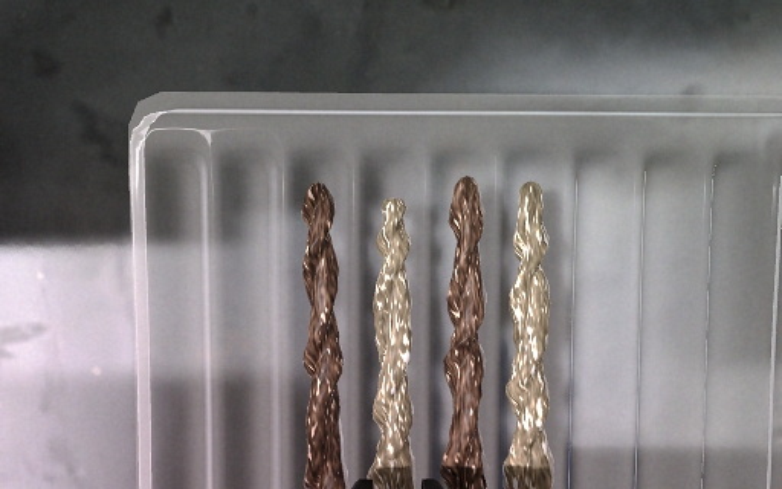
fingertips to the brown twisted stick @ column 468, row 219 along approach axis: 1.8 centimetres.
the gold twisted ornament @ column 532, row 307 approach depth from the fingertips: 1.3 centimetres.
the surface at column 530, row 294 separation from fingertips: 4.9 centimetres.
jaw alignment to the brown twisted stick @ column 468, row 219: 1.4 centimetres right; 5.3 centimetres up.
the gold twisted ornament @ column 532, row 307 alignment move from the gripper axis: 2.7 centimetres right; 3.6 centimetres up.
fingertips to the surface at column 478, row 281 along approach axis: 1.5 centimetres.
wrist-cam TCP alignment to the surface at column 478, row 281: 1.7 centimetres right; 4.1 centimetres up.
